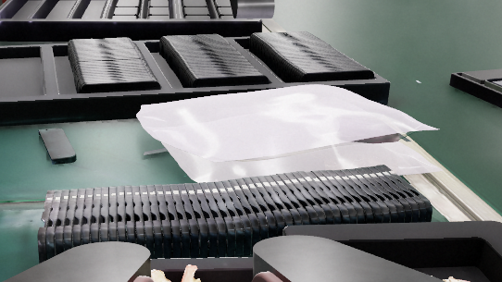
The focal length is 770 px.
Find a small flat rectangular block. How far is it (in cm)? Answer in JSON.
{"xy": [59, 139], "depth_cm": 64.2}
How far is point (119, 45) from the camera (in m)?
0.842
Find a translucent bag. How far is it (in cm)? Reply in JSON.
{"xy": [253, 118], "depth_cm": 58.7}
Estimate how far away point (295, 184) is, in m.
0.513
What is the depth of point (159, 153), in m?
0.626
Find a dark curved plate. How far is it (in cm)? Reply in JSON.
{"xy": [321, 214], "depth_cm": 47.4}
